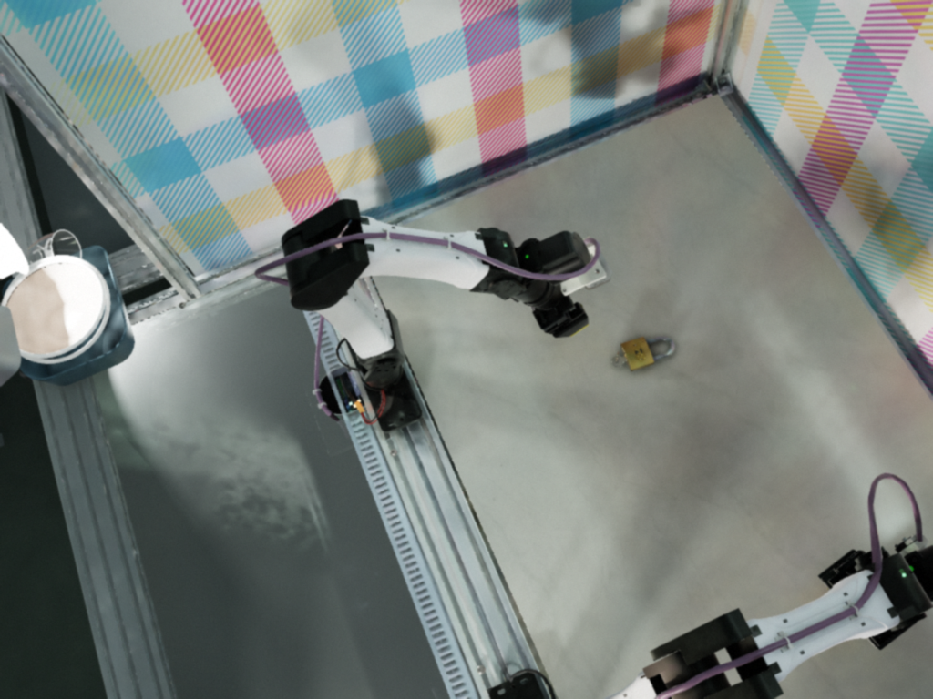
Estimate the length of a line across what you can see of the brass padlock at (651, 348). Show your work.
True size ~ 8.2 cm
Edge pixels: (626, 357), (673, 342)
Size in the image = sqrt((673 - 626)**2 + (357 - 342)**2) = 49 px
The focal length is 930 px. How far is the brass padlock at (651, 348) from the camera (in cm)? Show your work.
Distance from the camera = focal length * true size / size in the image = 930 * 8.2 / 49 = 155.6 cm
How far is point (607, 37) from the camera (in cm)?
150.8
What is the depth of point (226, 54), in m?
1.23
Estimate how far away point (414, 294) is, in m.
1.57
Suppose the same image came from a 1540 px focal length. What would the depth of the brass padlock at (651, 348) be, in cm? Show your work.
Distance from the camera = focal length * true size / size in the image = 1540 * 8.2 / 49 = 257.7 cm
